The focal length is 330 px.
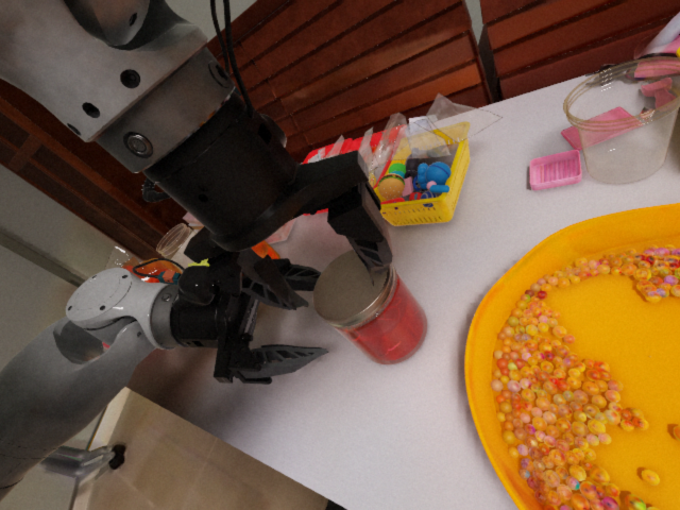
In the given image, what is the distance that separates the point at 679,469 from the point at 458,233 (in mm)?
270

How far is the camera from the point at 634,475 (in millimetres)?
203

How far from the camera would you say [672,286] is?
9.99 inches

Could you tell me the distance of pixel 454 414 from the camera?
0.925ft

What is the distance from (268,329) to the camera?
1.598 feet

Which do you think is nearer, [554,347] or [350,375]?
[554,347]

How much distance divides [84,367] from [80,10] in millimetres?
351

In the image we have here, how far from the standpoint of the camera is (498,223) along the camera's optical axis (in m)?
0.384

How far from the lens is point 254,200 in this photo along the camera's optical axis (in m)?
0.183

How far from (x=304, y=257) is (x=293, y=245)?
53 mm

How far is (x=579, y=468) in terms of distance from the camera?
0.213m

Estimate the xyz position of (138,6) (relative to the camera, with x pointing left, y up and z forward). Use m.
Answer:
(0.086, 0.105, 0.139)

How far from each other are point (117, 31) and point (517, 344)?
0.332 metres

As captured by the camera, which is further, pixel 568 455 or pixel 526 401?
pixel 526 401

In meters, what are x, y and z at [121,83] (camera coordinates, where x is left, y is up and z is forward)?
(0.088, 0.069, 0.132)

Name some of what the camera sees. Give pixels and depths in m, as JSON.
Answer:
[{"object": "plastic bag", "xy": [472, 118], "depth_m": 0.422}, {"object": "orange bowl", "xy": [659, 372], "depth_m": 0.227}, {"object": "empty clear tub", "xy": [630, 100], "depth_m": 0.325}, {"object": "glass jar", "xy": [400, 311], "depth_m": 0.298}]

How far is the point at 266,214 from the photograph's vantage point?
7.43 inches

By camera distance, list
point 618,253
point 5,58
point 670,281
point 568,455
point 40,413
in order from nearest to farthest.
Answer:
point 5,58, point 568,455, point 670,281, point 618,253, point 40,413
